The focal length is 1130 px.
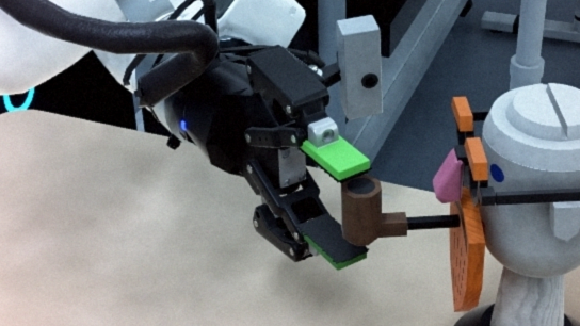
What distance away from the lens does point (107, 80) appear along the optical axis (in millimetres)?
2246

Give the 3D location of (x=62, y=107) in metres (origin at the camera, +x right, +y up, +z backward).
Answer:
(-0.424, 0.104, -2.105)

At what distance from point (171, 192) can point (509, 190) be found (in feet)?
1.185

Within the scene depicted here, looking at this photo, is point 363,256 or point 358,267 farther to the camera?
point 358,267

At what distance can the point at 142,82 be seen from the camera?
78.1 centimetres

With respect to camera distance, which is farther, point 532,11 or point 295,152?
point 532,11

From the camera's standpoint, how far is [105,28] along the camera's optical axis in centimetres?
68.6

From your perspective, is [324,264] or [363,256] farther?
[324,264]

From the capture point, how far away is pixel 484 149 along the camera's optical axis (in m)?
0.666

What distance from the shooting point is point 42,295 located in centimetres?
83.2

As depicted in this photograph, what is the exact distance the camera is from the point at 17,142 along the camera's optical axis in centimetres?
100.5

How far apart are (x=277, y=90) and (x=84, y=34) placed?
0.401ft

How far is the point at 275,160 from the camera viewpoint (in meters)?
0.738

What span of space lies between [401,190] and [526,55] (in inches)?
44.19

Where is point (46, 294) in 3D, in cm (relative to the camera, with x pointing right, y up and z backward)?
(-18.0, -9.7, -83.3)

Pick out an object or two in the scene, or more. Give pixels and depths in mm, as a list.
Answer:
- glasses (449,169): 670 mm
- pipe (367,200): 673 mm

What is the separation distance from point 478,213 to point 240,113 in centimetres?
17.9

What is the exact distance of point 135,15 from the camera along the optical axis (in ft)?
2.679
